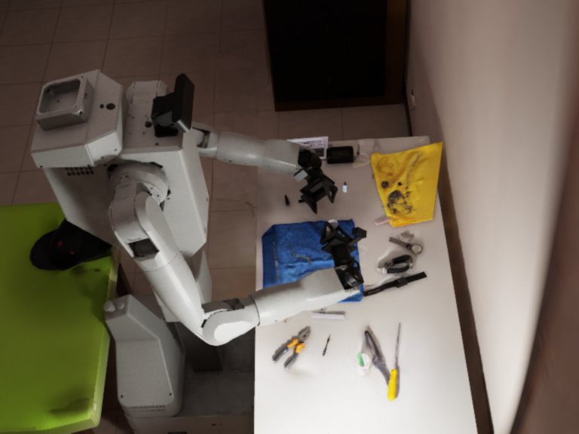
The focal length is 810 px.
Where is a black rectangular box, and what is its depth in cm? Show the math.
Pixel: (341, 151)
Opposite edges: (326, 155), (353, 154)
Size in pixels = √((353 − 326)² + (155 − 154)²) = 27 px
Physical size ≈ 9.8 cm
Depth = focal length × physical size / size in pixels = 810 × 9.8 / 27 = 294.0 cm
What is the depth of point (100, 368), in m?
2.861
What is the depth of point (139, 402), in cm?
297.3
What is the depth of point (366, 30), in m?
3.902
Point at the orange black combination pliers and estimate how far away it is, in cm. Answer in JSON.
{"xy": [302, 340], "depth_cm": 251.9}
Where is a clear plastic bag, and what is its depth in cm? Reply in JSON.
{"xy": [362, 153], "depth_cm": 298.6}
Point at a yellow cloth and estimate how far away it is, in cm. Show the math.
Pixel: (421, 170)
Opposite edges: (378, 190), (437, 181)
Size in pixels = √((437 − 378)² + (190 − 181)²) = 60 px
Physical size ≈ 21.4 cm
Depth = focal length × physical size / size in pixels = 810 × 21.4 / 60 = 288.9 cm
